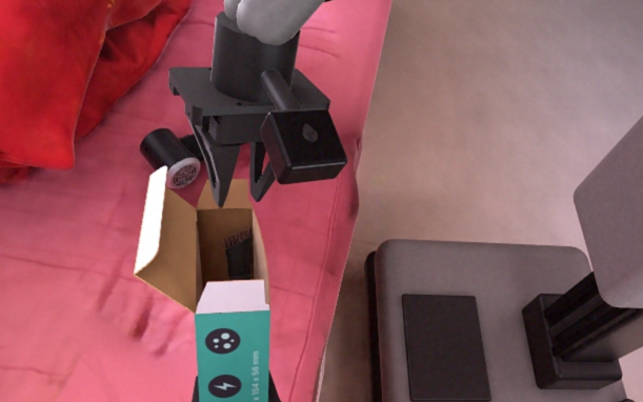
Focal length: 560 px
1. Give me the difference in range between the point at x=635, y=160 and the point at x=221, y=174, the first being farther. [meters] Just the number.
0.180
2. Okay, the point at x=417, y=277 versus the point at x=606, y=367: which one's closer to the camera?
point at x=606, y=367
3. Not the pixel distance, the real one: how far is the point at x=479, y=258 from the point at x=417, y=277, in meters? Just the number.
0.145
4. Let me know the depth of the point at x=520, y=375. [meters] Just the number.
1.022
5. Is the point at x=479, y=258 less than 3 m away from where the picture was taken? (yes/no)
yes
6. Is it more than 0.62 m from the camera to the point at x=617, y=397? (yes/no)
yes
